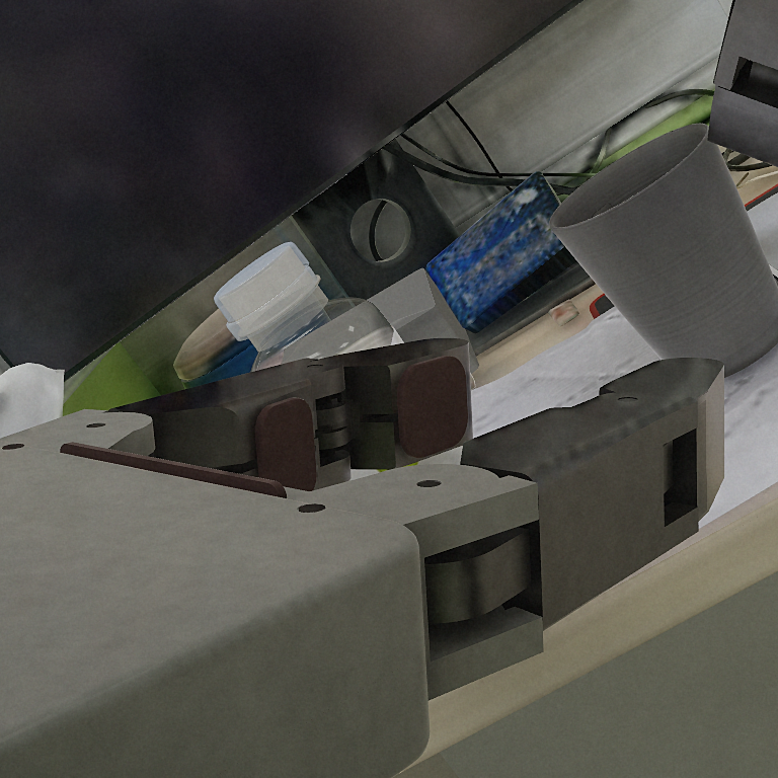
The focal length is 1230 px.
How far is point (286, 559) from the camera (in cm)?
20.3
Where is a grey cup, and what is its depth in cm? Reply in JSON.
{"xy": [636, 233], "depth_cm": 54.3}
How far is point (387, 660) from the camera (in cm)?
20.3
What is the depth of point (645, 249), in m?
0.55
